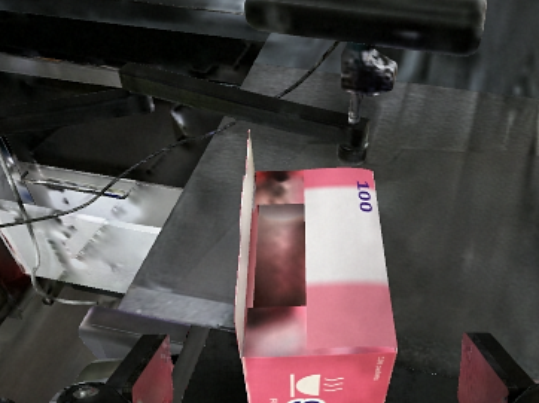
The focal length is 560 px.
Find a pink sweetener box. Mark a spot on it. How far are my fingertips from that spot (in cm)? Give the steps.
Where the fingertips would meet: pixel (315, 348), depth: about 17.8 cm
Pink sweetener box: pixel (328, 365), depth: about 24.4 cm
Forward = object depth - fingertip depth = 24.4 - 17.8 = 6.6 cm
Right of the fingertips: about 0.7 cm
Down from the fingertips: about 1.7 cm
Total distance = sqrt(forward^2 + right^2 + down^2) = sqrt(6.6^2 + 0.7^2 + 1.7^2) = 6.9 cm
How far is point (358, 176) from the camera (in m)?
0.309
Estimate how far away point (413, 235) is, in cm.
49.6
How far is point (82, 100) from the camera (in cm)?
54.4
